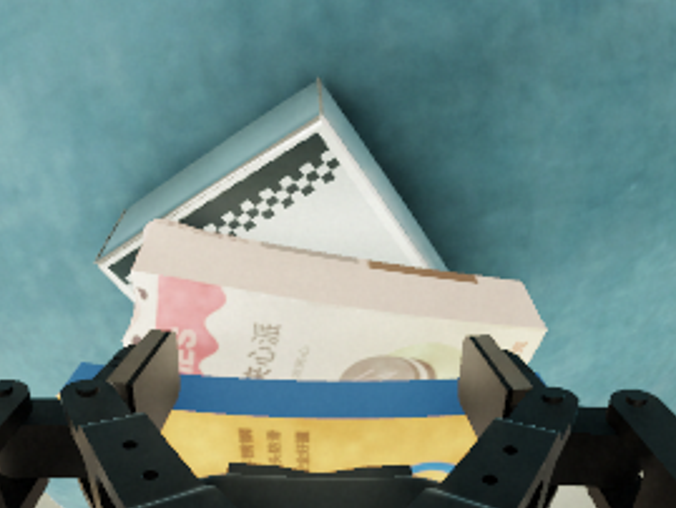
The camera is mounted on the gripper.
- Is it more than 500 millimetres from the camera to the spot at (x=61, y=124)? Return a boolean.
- false
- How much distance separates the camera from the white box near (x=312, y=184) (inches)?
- The white box near (x=312, y=184) sits about 7.7 inches away.
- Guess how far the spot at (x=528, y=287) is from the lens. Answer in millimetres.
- Somewhere near 298 millimetres.
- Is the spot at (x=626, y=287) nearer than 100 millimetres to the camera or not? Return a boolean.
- false
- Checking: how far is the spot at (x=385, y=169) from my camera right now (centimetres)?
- It's 24.8 centimetres away.
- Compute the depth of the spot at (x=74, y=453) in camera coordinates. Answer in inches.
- Around 3.7 inches.
